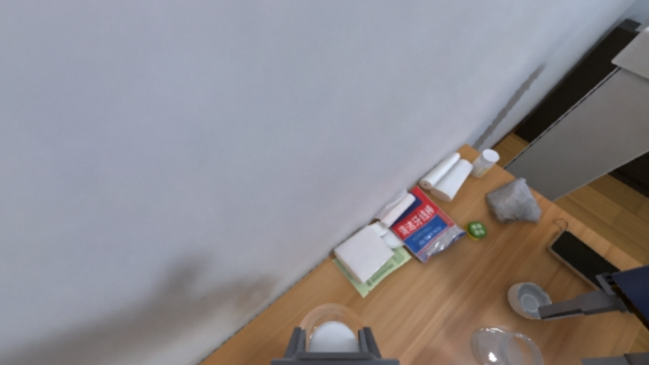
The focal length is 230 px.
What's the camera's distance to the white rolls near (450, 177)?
56.2 cm.

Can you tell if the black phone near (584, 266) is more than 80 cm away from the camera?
No

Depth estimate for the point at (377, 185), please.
It's roughly 38.8 cm from the lens.

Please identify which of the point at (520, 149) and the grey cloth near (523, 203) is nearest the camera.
The grey cloth near (523, 203), it seems.

